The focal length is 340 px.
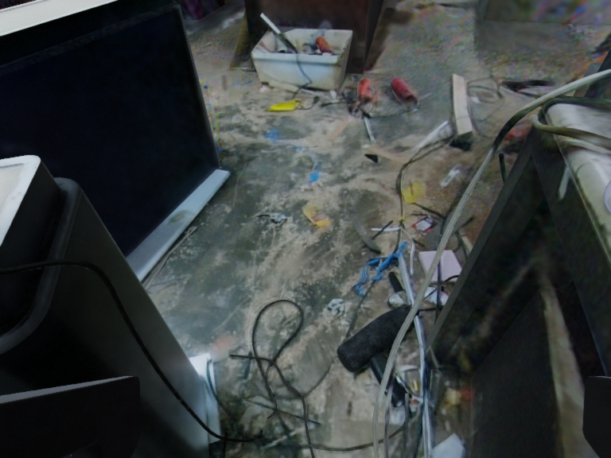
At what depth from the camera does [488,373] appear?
2.478 feet

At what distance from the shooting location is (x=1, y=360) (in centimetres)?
28.6

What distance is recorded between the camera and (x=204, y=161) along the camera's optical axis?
141.7cm

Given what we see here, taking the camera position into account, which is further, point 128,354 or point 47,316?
point 128,354

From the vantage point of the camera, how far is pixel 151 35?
1028 mm

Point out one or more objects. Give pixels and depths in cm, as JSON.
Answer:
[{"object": "hose", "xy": [472, 186], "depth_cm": 53.5}, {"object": "black cord", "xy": [114, 293], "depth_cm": 35.5}, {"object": "pale wooden slat", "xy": [465, 130], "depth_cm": 164.7}, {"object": "long grey strip", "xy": [168, 233], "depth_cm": 123.9}]

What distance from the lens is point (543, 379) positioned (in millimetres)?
512

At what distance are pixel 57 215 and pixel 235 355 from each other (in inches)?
25.58

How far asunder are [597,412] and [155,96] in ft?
4.113

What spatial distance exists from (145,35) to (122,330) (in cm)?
92.6

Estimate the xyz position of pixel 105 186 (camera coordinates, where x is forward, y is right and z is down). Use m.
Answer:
(1.017, -0.595, -0.127)

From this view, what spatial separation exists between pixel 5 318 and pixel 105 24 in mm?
917

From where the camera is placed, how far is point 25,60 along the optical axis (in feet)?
2.469

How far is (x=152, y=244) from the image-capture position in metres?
1.203

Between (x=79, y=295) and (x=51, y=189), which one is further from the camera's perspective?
(x=51, y=189)

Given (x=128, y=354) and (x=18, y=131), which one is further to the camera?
(x=18, y=131)

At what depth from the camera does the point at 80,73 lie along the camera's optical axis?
2.841 feet

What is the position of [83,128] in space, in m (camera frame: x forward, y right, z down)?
(0.908, -0.591, -0.267)
